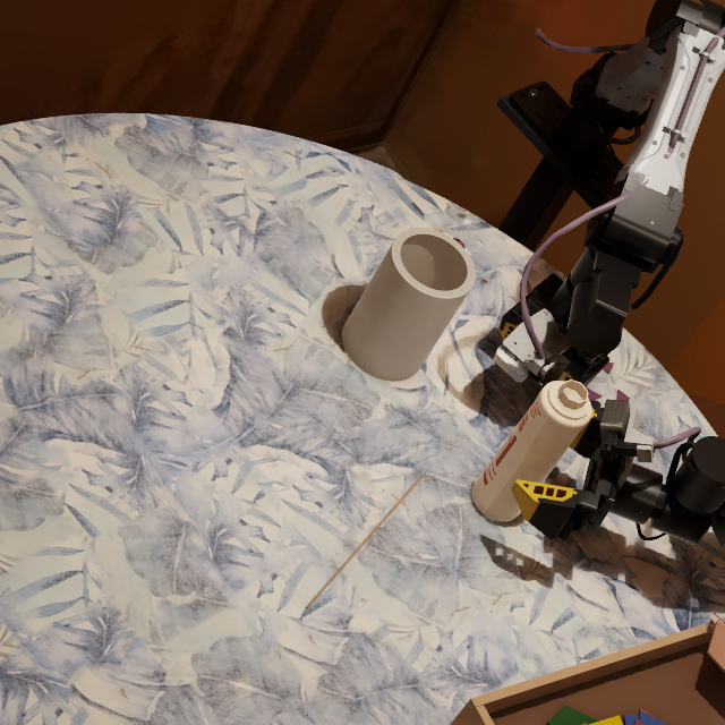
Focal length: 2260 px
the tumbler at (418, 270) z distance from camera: 2.45 meters
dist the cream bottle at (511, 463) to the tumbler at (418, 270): 0.26 meters
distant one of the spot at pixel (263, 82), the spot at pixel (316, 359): The spot at pixel (263, 82)
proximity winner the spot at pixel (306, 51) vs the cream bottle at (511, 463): The cream bottle at (511, 463)
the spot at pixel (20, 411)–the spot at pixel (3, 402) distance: 0.02 meters
